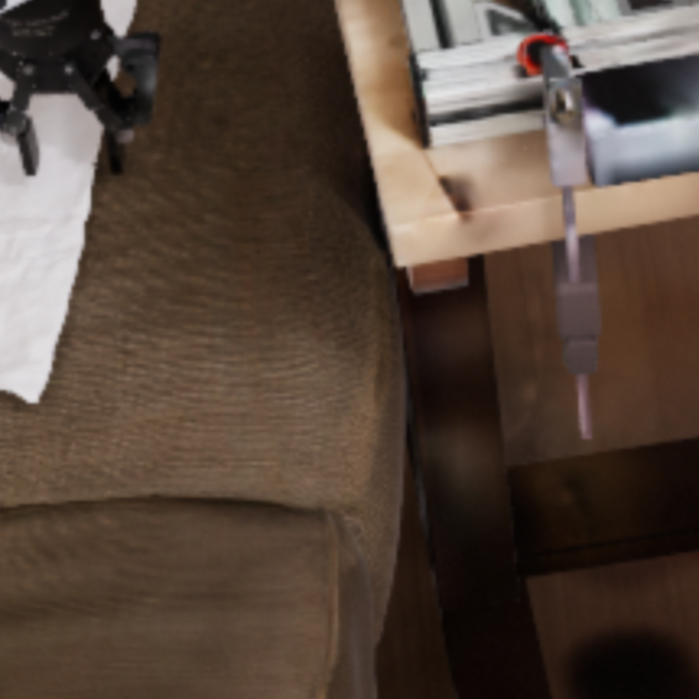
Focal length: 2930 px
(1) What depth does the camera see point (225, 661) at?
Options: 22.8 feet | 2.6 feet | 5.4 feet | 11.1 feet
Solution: 5.4 feet
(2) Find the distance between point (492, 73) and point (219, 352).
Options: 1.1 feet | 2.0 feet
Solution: 1.1 feet
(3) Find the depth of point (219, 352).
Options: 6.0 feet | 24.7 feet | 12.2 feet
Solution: 6.0 feet
